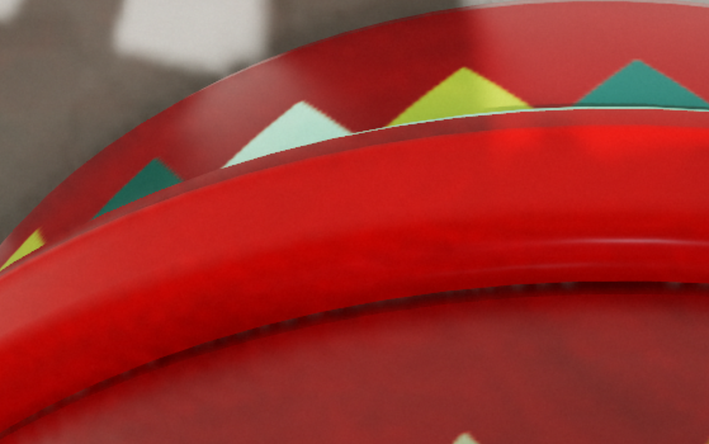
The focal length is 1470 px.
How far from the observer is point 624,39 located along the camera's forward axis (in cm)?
17.3

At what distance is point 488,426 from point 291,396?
0.02 metres

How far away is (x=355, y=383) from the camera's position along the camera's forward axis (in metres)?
0.13

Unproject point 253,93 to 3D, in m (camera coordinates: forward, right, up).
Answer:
(0.184, -0.013, 0.016)

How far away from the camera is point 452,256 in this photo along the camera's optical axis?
0.14 metres

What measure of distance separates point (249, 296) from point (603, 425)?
1.60 inches

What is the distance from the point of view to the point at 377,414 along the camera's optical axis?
121 millimetres

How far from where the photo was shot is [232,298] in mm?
142

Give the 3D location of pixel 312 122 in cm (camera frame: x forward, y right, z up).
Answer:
(16.8, -0.5, 1.1)

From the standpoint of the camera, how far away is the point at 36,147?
0.22 m

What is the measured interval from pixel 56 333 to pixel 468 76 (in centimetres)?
5.4

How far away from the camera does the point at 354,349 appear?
0.432ft

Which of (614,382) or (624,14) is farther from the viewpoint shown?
(624,14)

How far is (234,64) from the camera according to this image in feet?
0.68

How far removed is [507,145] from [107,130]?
8.7cm

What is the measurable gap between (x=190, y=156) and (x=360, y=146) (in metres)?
0.03

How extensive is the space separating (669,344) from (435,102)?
49 millimetres

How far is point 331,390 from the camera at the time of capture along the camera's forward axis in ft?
0.41

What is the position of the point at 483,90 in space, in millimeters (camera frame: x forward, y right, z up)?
(164, 14, 15)
